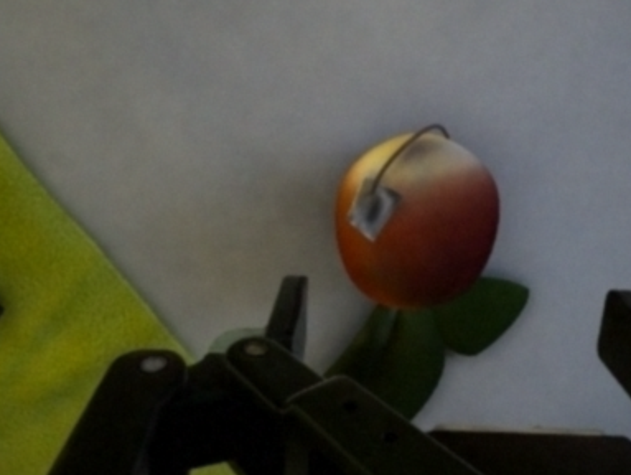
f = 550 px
the surface at [107, 231] distance from lens (cm) ... 30.1
the surface at [152, 33] observed depth (cm) ... 26.6
the surface at [79, 393] depth value (cm) ... 32.8
the surface at [331, 187] camera distance (cm) ... 28.4
the surface at [473, 253] camera depth (cm) ... 22.7
the surface at [112, 40] z distance from camera (cm) ... 26.8
distance between the surface at [79, 393] and the surface at [331, 187] (cm) ... 18.4
the surface at [45, 347] depth value (cm) ... 32.0
